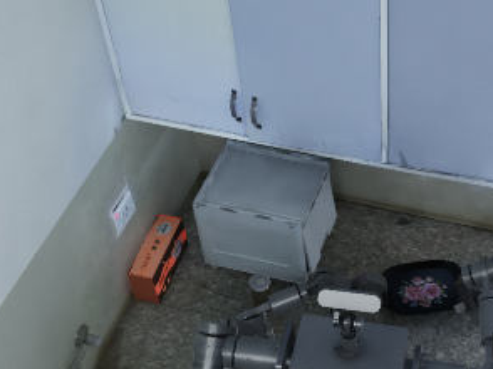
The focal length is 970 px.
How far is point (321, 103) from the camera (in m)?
2.645
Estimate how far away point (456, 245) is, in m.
3.333
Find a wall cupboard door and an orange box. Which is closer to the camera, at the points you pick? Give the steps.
Wall cupboard door: pixel (467, 126), depth ≈ 257.3 cm
Orange box: pixel (158, 275), depth ≈ 313.1 cm
Compare the depths: 257.3 < 313.1
Answer: wall cupboard door
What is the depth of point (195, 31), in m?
2.595
